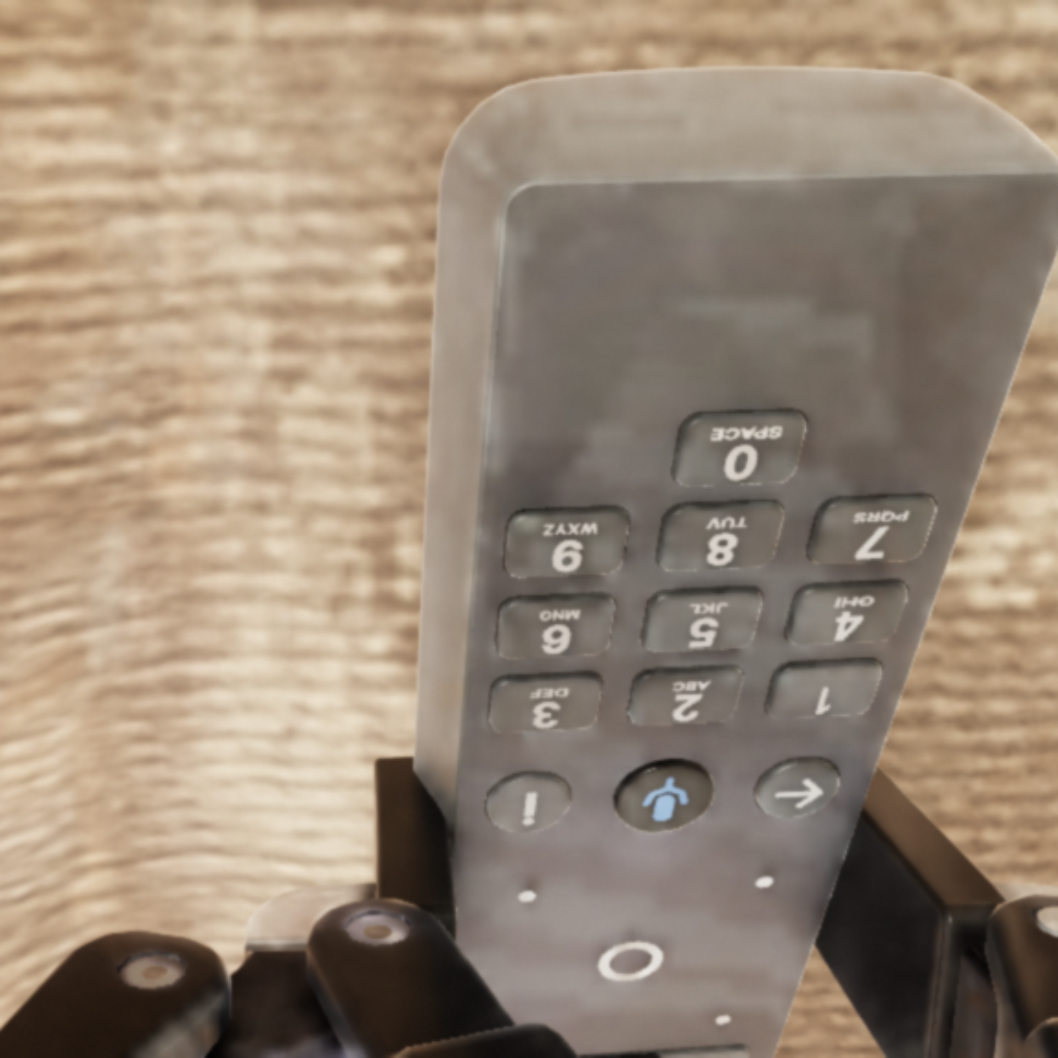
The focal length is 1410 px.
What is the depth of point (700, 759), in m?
0.139
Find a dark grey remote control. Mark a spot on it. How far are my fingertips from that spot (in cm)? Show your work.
Where the fingertips would meet: pixel (616, 829), depth ≈ 16.7 cm
Dark grey remote control: pixel (671, 392), depth ≈ 11.2 cm
Forward = object depth - fingertip depth = 11.2 - 16.7 = -5.5 cm
Right of the fingertips ≈ -0.6 cm
Down from the fingertips ≈ -4.6 cm
Total distance = √(forward² + right² + down²) = √((-5.5)² + (-0.6)² + (-4.6)²) = 7.2 cm
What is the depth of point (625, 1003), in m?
0.165
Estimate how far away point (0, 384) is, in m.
0.160
